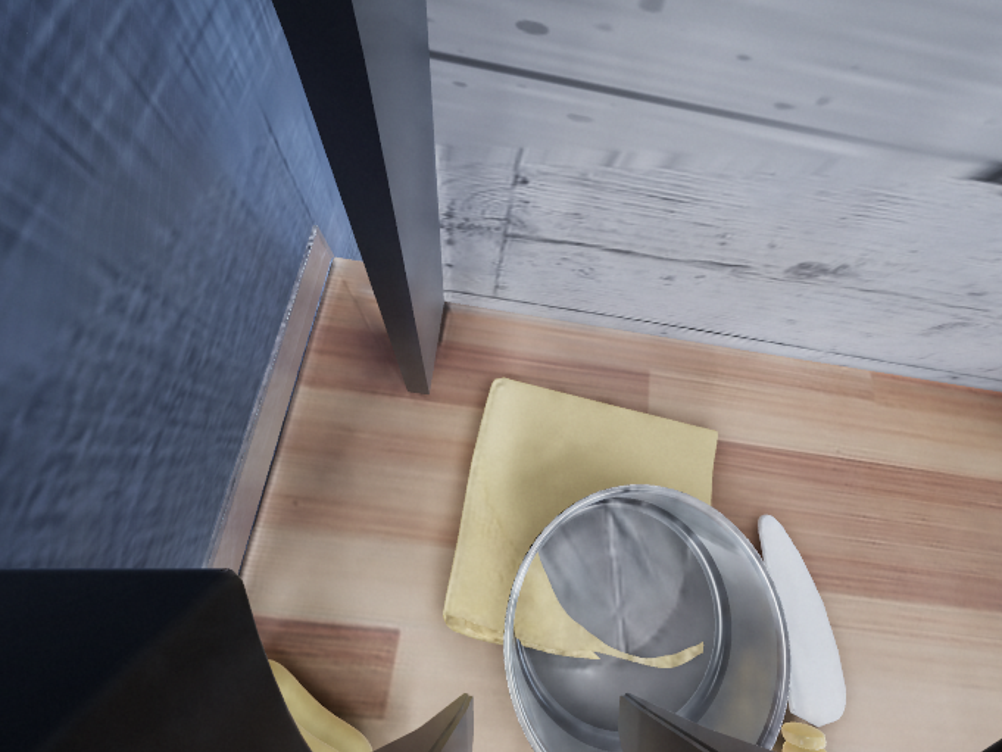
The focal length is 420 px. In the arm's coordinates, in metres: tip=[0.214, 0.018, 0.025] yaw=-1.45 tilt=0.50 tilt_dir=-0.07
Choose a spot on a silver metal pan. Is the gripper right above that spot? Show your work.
Silver metal pan: at (655, 573)
Spot straight below the gripper: (517, 634)
Error right in the image ≈ 0.059 m
Error up in the image ≈ 0.020 m
Image right, in the arm's axes = (cos(yaw), sin(yaw)) = (cos(-1.45), sin(-1.45)) = (0.121, -0.993)
Image up, in the arm's axes = (-sin(yaw), cos(yaw)) = (0.993, 0.121)
Move = error right × image right + error up × image up = 0.059 × (0.121, -0.993) + 0.020 × (0.993, 0.121) = (0.027, -0.056) m
Goal = tip + move = (0.214, 0.018) + (0.027, -0.056) = (0.241, -0.038) m
Distance to move = √(0.027² + (-0.056)²) = 0.062 m
Lined up (within 0.02 m)? 0.062 ≥ 0.02, so no
